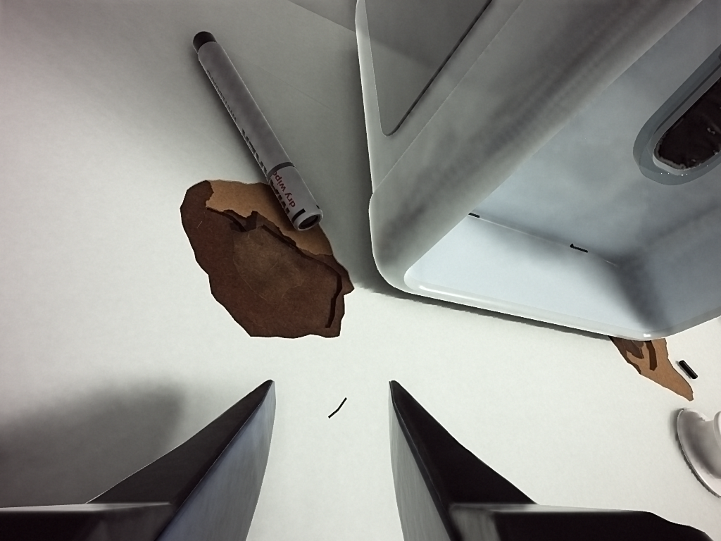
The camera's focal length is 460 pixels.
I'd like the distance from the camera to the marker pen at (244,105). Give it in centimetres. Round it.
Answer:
Depth: 25 centimetres.
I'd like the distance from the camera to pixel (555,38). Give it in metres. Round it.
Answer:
Depth: 0.14 metres.
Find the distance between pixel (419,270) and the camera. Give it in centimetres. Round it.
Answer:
24 centimetres from the camera.
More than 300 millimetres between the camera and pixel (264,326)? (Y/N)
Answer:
N
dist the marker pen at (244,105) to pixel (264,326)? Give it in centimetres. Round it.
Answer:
~12 centimetres
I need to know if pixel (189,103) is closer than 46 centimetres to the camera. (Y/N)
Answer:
Y
